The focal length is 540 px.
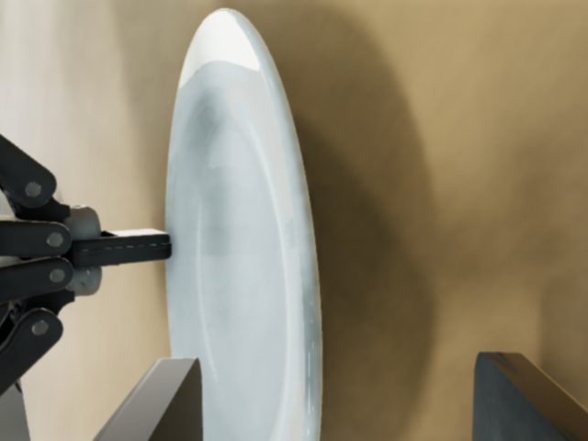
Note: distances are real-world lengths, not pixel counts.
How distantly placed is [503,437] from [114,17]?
283mm

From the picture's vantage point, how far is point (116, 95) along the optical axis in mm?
293

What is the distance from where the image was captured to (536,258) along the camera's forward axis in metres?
0.092

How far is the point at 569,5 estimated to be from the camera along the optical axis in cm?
8.4

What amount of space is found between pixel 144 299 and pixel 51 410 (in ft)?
1.144

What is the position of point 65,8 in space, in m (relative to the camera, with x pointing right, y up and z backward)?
(-0.159, 0.147, -0.382)

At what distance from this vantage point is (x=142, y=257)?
215 mm

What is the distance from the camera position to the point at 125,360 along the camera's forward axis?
31.0 centimetres

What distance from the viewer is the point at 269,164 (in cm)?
11.4

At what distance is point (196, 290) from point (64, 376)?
326mm

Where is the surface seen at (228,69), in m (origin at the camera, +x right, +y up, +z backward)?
(-0.017, 0.038, -0.139)

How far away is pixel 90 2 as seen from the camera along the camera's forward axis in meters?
0.325

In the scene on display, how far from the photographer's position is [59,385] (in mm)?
498

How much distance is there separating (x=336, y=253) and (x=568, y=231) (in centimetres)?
6.2

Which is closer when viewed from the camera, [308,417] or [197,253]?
[308,417]

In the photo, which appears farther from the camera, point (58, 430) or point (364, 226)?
point (58, 430)

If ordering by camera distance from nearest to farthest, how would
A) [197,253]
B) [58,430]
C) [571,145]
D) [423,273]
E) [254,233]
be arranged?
[571,145]
[423,273]
[254,233]
[197,253]
[58,430]
